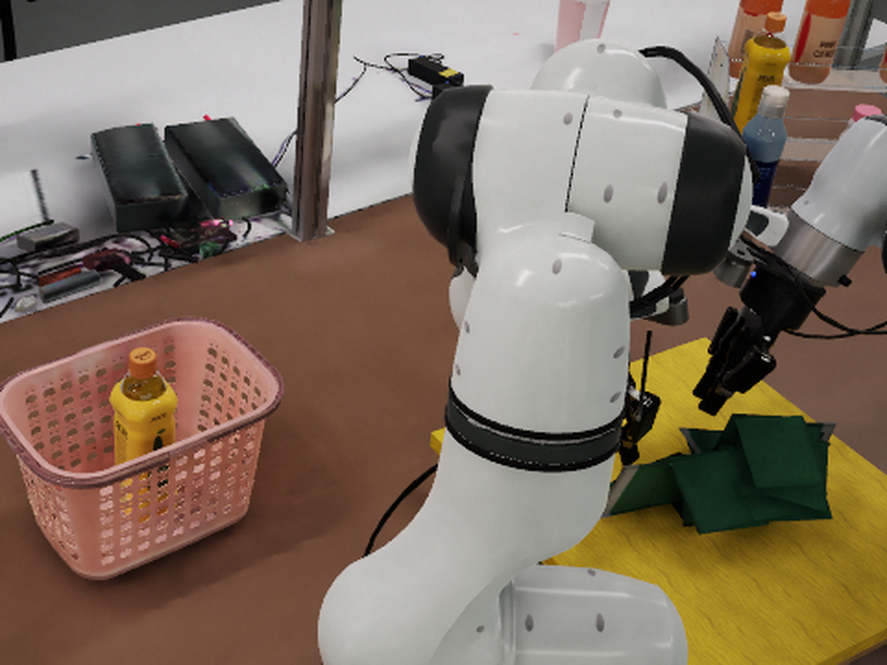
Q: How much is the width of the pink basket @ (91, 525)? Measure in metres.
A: 0.29
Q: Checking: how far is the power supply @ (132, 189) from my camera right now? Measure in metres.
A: 2.04
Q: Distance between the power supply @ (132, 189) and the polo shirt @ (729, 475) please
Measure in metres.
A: 0.99
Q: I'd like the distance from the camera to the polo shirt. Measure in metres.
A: 1.45
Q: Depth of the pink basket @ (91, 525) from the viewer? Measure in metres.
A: 1.40
